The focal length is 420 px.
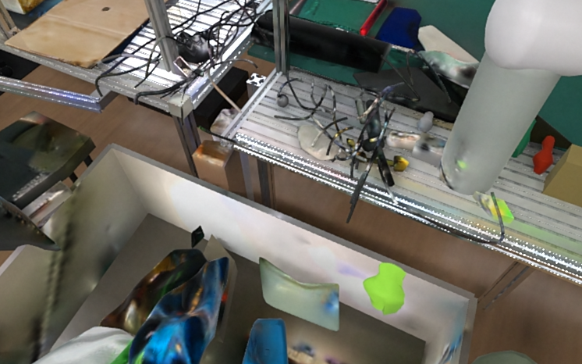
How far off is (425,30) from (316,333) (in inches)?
35.59

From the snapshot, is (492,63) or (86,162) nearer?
(492,63)

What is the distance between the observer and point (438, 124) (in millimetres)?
985

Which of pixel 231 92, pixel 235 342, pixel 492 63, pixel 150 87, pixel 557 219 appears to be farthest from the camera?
pixel 231 92

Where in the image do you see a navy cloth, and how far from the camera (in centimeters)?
(406,28), 118.6 centimeters

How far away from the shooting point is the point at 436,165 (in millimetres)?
905

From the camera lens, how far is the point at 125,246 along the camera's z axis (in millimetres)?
1351

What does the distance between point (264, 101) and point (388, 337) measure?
0.732 meters

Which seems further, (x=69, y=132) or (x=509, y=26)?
(x=69, y=132)

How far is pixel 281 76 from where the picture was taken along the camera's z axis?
1095 millimetres

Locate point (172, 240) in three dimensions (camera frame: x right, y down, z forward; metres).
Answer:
(-0.388, 0.189, 1.361)

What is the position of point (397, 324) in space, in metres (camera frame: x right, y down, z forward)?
(0.297, 0.397, 1.170)

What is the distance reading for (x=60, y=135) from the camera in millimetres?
1103

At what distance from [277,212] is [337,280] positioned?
27.1 centimetres

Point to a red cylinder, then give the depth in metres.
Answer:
[365,26], 1.176 metres

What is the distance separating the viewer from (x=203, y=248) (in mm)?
1341

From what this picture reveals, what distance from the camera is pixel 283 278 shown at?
0.982 metres

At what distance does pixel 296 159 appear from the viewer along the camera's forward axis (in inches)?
36.94

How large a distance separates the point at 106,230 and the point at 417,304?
35.85 inches
